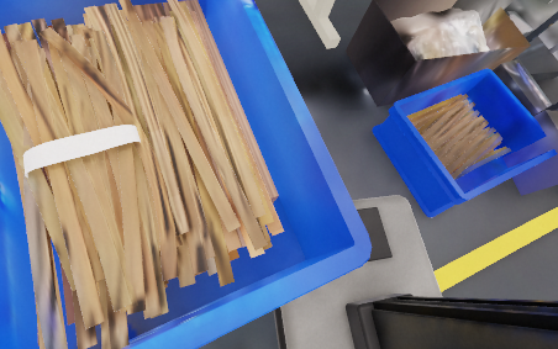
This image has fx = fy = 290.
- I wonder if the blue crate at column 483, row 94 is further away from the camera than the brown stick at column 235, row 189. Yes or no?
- yes
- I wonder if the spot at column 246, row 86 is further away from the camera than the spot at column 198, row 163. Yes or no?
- yes
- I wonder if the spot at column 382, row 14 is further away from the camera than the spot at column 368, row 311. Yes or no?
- yes
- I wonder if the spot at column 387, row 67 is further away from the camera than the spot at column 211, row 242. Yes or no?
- yes
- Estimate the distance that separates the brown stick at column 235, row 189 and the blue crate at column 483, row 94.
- approximately 140.7 cm
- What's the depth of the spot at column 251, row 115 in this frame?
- approximately 55.3 cm
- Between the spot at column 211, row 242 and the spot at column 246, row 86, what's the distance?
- approximately 29.1 cm
